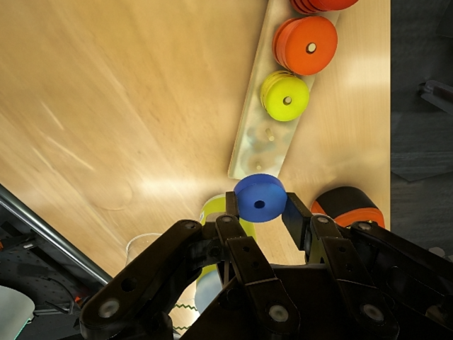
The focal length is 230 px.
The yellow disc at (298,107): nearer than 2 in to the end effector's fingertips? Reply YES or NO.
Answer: NO.
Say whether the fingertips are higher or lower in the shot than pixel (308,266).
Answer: Higher.
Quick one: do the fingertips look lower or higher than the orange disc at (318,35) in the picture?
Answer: Lower.
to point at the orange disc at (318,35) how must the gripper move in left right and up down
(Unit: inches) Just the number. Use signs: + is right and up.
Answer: 1.7, 4.5
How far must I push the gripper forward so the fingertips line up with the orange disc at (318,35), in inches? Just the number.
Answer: 1.2
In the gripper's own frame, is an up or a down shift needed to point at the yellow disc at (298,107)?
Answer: up
